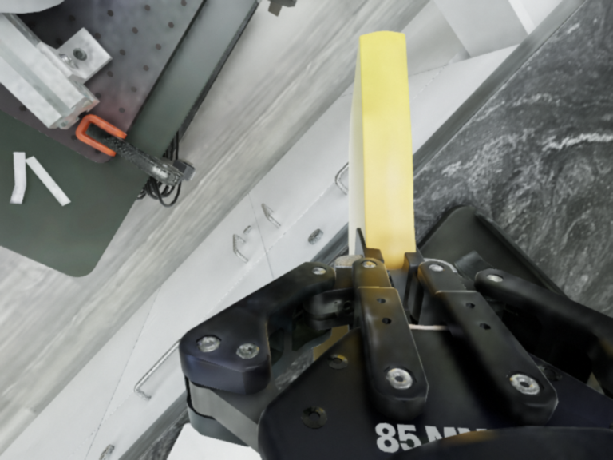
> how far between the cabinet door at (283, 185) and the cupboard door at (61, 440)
About 0.682 metres.
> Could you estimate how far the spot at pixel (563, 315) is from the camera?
About 0.101 metres.
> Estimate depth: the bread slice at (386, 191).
About 0.149 metres.
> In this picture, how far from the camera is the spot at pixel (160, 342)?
About 0.650 metres.
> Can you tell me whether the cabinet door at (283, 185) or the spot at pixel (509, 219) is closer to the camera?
The spot at pixel (509, 219).
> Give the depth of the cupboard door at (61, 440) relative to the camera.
About 0.695 metres.
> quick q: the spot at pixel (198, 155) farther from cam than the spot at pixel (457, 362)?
Yes.
